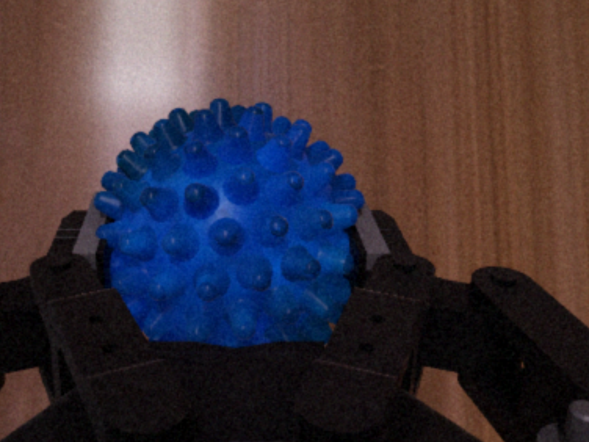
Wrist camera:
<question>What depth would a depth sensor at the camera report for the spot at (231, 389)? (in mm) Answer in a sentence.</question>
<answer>The distance from the camera to the spot at (231, 389) is 124 mm.</answer>
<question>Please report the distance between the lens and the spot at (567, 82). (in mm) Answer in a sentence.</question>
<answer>The distance from the camera to the spot at (567, 82) is 341 mm.</answer>
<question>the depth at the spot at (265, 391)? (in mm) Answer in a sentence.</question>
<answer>Seen from the camera, the spot at (265, 391) lies at a depth of 124 mm.</answer>
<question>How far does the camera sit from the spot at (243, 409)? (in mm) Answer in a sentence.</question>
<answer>The distance from the camera to the spot at (243, 409) is 120 mm.</answer>
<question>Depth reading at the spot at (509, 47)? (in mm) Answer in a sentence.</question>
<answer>In camera coordinates, the spot at (509, 47) has a depth of 338 mm.</answer>
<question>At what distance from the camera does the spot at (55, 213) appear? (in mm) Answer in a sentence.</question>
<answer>The z-distance from the camera to the spot at (55, 213) is 315 mm.</answer>
